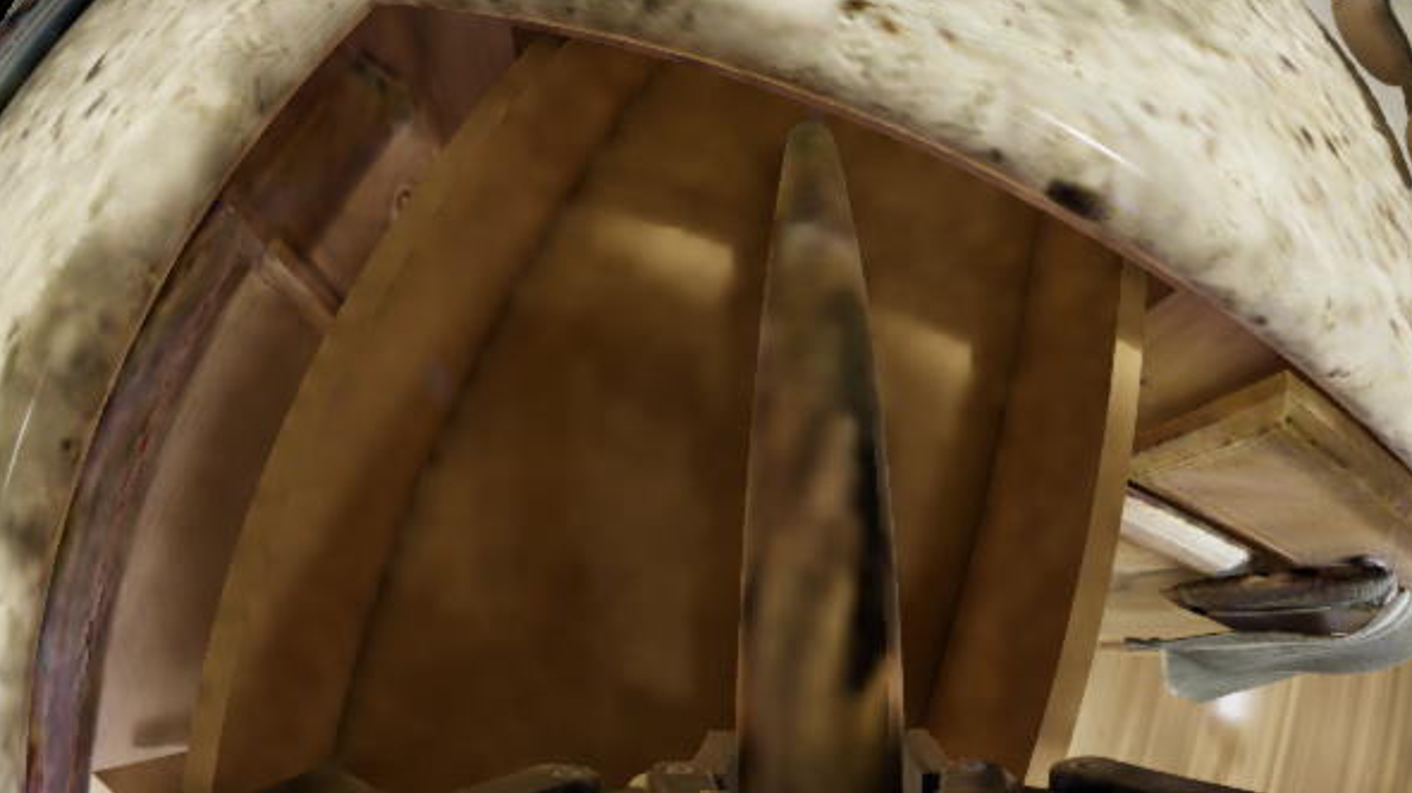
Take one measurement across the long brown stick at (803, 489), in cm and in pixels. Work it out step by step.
Actual size ≈ 3.7 cm
Opposite edges: (748, 490), (888, 488)
Size in the image = √((888 - 748)² + (490 - 488)²) = 140 px
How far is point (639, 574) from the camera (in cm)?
24.3
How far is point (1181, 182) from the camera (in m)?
0.127
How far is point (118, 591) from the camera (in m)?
0.119
